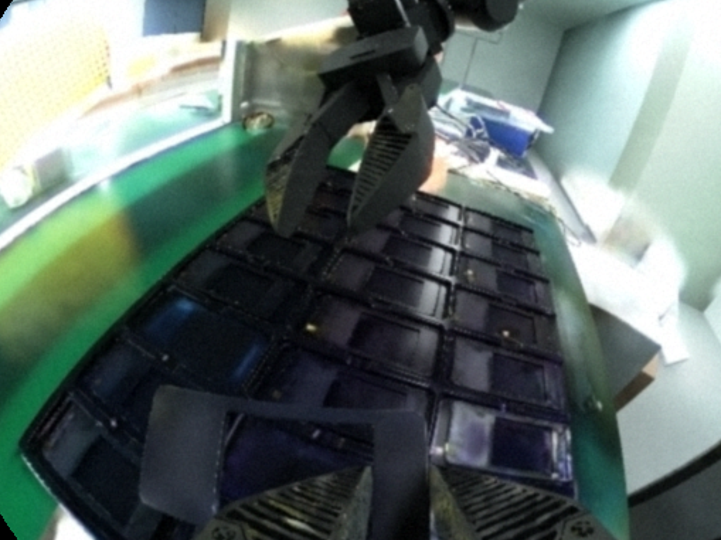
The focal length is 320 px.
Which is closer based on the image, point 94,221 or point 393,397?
point 393,397

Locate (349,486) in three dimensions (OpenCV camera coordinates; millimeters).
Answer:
(-4, 56, 70)

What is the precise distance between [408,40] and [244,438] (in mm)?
283

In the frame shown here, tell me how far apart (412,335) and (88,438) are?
272 mm

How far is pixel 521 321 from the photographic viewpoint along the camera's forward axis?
0.990 feet

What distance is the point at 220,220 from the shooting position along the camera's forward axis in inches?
16.45

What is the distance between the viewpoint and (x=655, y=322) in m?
0.50

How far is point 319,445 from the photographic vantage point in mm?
185

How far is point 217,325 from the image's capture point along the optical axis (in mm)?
246

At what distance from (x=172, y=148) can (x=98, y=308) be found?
487 millimetres

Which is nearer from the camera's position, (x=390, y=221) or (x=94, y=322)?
(x=94, y=322)

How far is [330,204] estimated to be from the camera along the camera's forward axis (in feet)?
1.40

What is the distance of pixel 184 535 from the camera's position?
121 mm

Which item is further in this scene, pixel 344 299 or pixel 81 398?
pixel 344 299

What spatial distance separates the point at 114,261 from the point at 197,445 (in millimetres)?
343

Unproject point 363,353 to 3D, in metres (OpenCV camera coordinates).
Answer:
(0.002, 0.065, 0.244)

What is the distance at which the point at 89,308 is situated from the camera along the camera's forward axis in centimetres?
26.2
